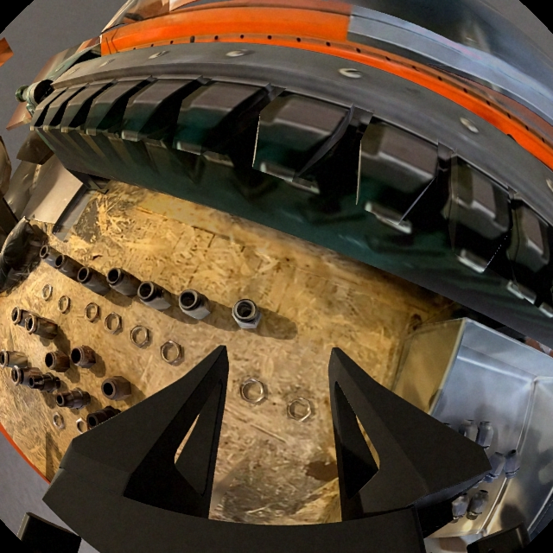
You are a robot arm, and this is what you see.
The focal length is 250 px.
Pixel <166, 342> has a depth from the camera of 0.260 meters.
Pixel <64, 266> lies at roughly 0.253 meters from the camera.
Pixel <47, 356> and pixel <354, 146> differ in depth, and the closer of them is pixel <354, 146>.
